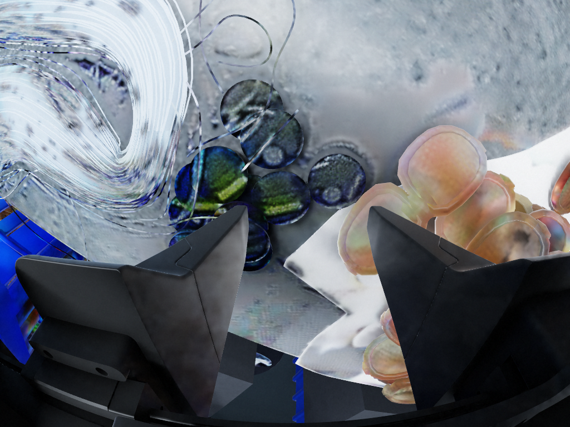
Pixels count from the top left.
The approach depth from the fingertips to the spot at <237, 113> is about 52 millimeters.
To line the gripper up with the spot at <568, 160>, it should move 210 millimeters right and 23 millimeters up.
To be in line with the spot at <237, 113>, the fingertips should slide 34 millimeters left.
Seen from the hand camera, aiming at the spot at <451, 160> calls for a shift up.
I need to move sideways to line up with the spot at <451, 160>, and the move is 77 millimeters right.
